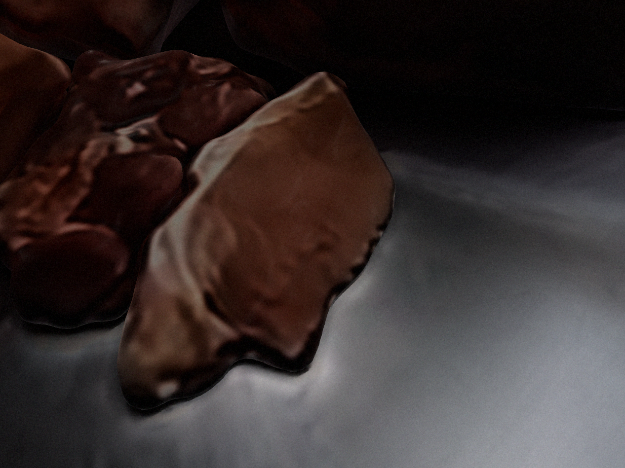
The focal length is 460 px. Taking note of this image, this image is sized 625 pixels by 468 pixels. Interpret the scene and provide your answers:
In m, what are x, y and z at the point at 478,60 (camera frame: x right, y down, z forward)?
(0.066, -0.069, 0.185)

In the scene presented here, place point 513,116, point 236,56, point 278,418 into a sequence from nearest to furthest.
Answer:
point 278,418, point 513,116, point 236,56

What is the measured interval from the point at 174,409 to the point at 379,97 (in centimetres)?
16.4

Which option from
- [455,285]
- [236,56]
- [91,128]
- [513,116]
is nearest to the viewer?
[455,285]

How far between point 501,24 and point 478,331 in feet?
0.36

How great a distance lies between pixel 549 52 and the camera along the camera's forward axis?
17.4 cm

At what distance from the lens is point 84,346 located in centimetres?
13.3

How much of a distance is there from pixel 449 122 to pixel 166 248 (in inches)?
5.26

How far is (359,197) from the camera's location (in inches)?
6.09

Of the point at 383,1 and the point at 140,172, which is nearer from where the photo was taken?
the point at 140,172

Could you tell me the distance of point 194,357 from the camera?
0.12 metres

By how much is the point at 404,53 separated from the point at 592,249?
0.10 m

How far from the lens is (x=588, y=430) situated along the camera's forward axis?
0.346 ft

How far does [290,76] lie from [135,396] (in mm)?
182

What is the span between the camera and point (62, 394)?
12.3cm

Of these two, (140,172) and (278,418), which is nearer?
(278,418)

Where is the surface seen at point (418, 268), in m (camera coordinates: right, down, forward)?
(0.033, 0.011, 0.144)

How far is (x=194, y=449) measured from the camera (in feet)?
0.36

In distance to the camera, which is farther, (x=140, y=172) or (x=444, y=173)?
(x=444, y=173)

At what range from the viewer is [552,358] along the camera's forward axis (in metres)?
0.12

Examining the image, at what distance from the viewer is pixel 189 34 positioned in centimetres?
29.6

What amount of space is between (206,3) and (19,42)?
13.2 centimetres

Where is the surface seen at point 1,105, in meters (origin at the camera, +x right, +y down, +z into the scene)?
(-0.099, -0.041, 0.149)
